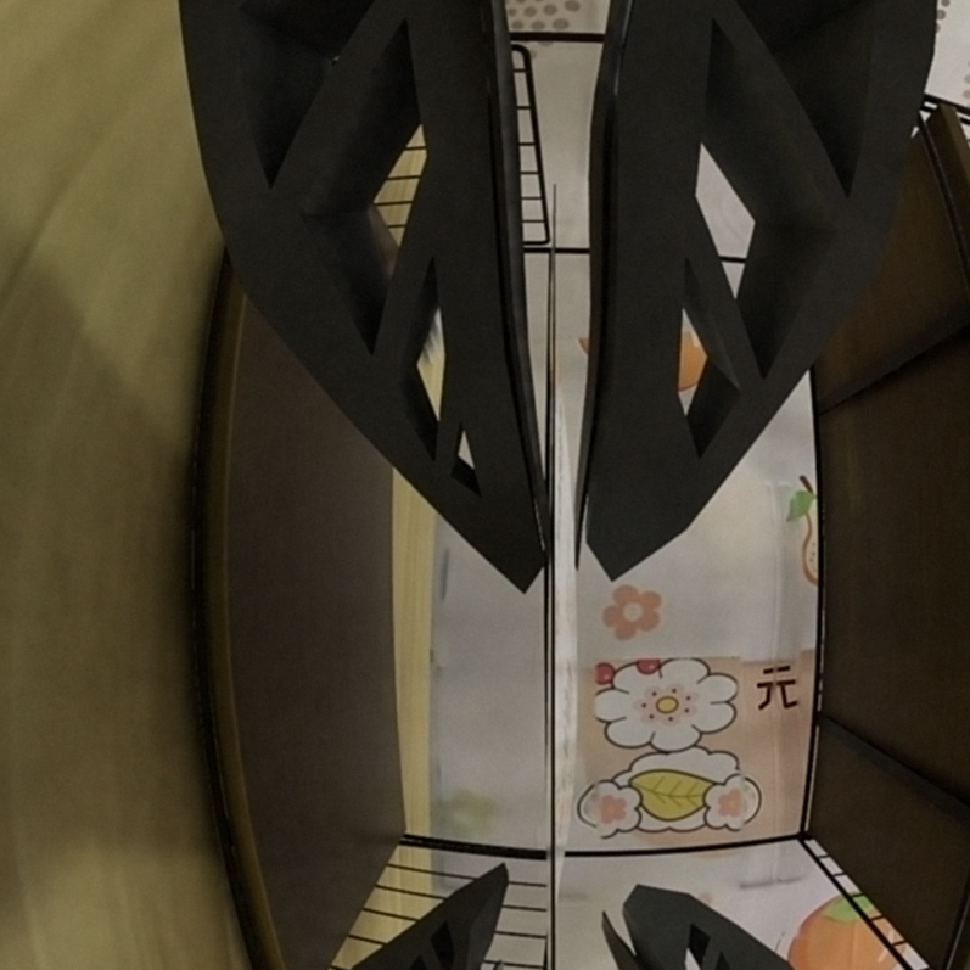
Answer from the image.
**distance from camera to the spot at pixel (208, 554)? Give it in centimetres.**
15.9 centimeters

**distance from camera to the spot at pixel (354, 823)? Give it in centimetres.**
24.4 centimeters

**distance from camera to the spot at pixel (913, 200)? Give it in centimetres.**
21.2 centimeters

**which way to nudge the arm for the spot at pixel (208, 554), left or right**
Left

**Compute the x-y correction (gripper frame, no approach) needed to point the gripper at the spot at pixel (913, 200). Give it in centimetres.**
Right by 16.6 centimeters, up by 17.6 centimeters

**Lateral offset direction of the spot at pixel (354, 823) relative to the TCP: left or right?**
Left

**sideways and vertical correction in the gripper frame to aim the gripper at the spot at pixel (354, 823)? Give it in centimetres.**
Left by 10.3 centimeters, down by 12.2 centimeters

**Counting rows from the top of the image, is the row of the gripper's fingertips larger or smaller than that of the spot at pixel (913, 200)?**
Larger

